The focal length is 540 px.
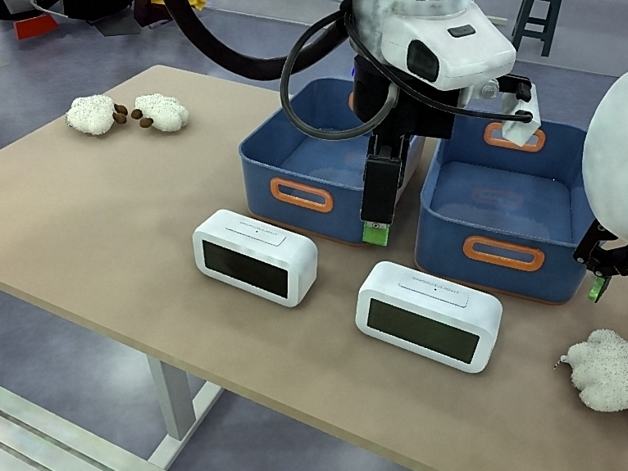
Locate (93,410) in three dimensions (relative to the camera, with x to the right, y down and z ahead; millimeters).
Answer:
(-609, 484, 1480)

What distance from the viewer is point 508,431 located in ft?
1.596

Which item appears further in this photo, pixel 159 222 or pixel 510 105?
pixel 159 222

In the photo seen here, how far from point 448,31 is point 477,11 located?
0.042m

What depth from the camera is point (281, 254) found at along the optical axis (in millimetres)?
562

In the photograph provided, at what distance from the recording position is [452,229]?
580 millimetres

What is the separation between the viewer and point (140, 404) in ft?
4.916

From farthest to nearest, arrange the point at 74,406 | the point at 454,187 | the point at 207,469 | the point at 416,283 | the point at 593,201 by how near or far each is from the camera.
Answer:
the point at 74,406
the point at 207,469
the point at 454,187
the point at 416,283
the point at 593,201

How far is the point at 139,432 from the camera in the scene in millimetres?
1433

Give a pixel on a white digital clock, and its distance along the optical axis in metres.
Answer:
(289, 273), 0.563 metres

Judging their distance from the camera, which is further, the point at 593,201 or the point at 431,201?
the point at 431,201

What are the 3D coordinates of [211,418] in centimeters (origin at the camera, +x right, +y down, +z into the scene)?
(-27.9, 50.0, 146.9)

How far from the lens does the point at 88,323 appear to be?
58.1 centimetres

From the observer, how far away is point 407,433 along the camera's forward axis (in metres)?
0.482

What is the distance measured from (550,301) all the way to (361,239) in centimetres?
22.7

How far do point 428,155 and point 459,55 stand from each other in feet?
1.666

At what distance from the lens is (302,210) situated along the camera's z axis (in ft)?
2.202

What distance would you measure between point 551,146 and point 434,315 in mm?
397

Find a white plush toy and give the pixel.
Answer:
[174, 116]
